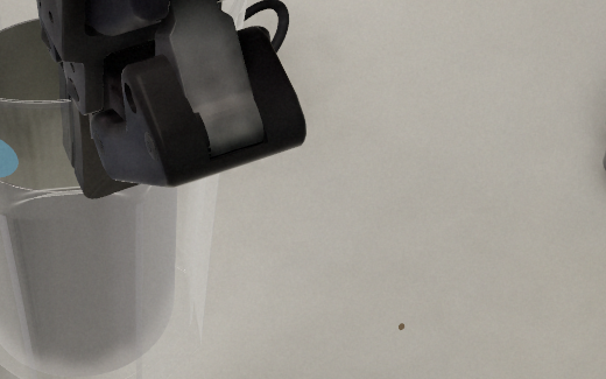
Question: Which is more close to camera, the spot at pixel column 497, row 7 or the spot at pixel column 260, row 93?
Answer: The spot at pixel column 260, row 93.

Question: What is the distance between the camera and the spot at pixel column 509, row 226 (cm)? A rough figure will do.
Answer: Close to 74 cm.

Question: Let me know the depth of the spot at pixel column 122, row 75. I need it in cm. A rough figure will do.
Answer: 35 cm or so.

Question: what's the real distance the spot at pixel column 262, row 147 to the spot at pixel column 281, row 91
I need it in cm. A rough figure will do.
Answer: Somewhere around 1 cm.

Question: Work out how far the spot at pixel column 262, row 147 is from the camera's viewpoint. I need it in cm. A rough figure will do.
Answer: Close to 35 cm.

